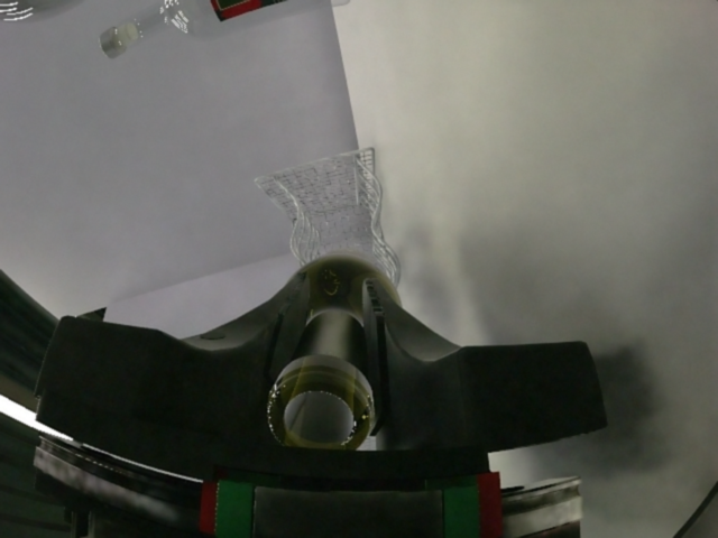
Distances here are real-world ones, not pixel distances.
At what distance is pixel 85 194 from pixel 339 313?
798 millimetres

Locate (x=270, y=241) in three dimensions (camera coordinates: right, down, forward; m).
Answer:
(-0.228, -0.071, 0.830)

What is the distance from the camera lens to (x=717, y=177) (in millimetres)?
20

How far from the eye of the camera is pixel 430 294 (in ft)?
0.764

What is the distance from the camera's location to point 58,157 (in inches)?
19.02

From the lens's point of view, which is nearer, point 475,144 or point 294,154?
point 475,144

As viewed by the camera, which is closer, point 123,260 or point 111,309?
point 123,260

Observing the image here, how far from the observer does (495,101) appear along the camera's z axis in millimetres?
71

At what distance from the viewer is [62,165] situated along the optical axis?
0.500m

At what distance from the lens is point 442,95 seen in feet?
0.348

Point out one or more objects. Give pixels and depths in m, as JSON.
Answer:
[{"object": "wire wine rack", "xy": [300, 258], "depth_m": 0.369}]

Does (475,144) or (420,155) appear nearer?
(475,144)

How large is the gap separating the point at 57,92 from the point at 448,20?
0.736 metres

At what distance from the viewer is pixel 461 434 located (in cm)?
3.3

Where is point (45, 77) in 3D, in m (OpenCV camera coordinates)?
(-0.603, -0.368, 0.346)

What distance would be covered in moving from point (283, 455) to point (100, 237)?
0.949 meters

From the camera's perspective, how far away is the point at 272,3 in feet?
0.659

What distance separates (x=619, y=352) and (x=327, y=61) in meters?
0.602
